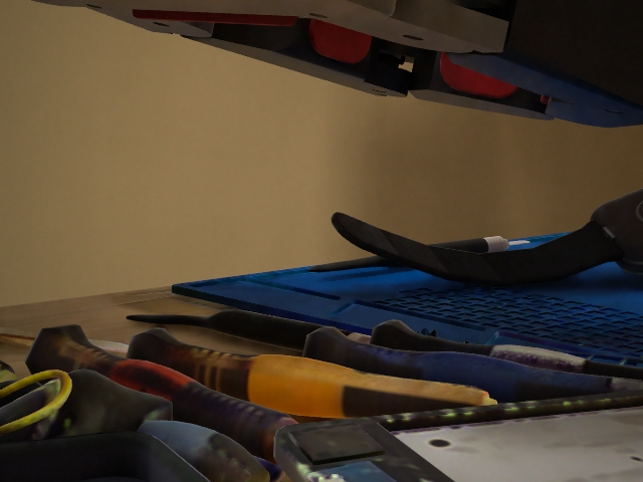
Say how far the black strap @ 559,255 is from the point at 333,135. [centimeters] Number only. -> 84.9
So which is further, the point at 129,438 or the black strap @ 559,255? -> black strap @ 559,255
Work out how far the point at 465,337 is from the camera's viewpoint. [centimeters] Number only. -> 52.4
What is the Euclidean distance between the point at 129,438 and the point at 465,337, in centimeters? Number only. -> 19.6
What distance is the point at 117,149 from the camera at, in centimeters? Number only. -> 169.0
